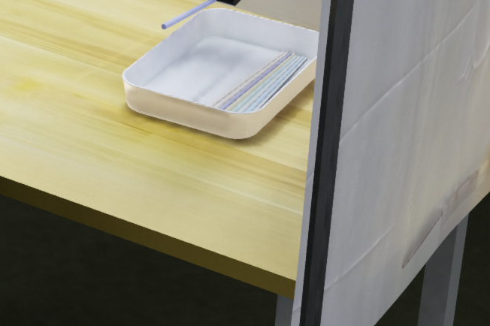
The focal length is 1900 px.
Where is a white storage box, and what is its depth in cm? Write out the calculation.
Location: (184, 99)
Opposite edges: (146, 53), (300, 91)
Size in pixels = sqrt((300 - 146)^2 + (91 - 53)^2) = 159 px
Real size: about 20.8 cm
Depth = focal length * real size / size in pixels = 1900 * 20.8 / 159 = 248.6 cm
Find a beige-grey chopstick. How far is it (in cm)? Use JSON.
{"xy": [253, 79], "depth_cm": 251.4}
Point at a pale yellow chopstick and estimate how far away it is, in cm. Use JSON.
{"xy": [250, 90], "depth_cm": 248.1}
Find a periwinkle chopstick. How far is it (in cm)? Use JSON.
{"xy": [173, 22], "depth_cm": 238.9}
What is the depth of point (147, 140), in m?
2.361
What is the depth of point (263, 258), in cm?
213.0
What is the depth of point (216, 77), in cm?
252.3
